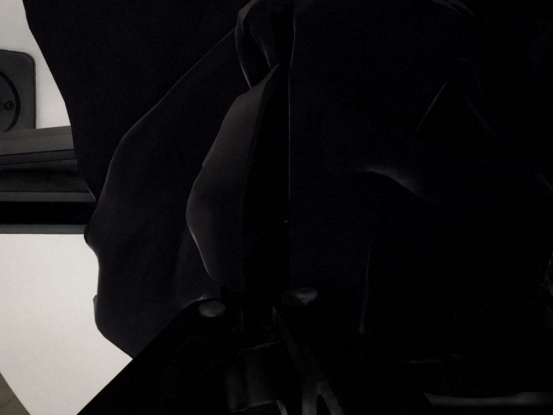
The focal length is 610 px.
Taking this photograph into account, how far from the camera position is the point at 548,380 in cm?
10.2

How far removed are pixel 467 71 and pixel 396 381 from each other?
0.214 feet

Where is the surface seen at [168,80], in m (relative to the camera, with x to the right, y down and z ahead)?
(-0.035, -0.041, 0.195)

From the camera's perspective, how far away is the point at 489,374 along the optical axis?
0.116 metres

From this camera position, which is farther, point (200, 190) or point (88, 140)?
point (88, 140)

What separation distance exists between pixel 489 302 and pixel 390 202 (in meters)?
0.025

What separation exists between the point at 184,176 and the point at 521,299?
118 mm

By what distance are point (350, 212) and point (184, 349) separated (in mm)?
41

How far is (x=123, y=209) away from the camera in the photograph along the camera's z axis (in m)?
0.197

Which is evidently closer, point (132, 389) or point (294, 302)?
point (132, 389)

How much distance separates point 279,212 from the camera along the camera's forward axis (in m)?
0.166

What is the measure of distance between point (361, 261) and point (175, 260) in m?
0.108

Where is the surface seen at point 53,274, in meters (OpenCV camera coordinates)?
(-0.184, 0.055, 0.501)

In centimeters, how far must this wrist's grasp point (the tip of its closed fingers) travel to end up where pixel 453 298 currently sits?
5.3

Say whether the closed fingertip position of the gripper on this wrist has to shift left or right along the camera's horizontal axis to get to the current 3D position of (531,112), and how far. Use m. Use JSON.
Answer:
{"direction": "right", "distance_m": 0.017}

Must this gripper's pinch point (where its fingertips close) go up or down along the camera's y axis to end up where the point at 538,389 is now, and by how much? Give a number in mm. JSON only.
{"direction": "down", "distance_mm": 19}

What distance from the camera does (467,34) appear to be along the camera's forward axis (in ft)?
0.335

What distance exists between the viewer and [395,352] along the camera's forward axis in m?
0.135

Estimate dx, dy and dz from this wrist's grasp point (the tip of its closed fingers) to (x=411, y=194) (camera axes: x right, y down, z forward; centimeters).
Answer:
(-0.6, -1.6, -5.6)

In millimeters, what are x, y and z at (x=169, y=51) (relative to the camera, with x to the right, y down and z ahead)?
(-33, -48, 189)

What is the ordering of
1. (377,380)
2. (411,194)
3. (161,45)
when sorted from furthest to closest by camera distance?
(161,45) > (411,194) > (377,380)

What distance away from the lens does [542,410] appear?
9.2cm

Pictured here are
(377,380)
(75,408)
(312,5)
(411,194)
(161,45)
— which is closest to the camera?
(377,380)

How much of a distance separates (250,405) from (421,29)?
7.8cm

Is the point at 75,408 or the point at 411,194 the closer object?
the point at 411,194

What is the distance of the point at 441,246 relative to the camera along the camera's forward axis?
0.111 metres

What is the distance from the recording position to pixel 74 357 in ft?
1.741
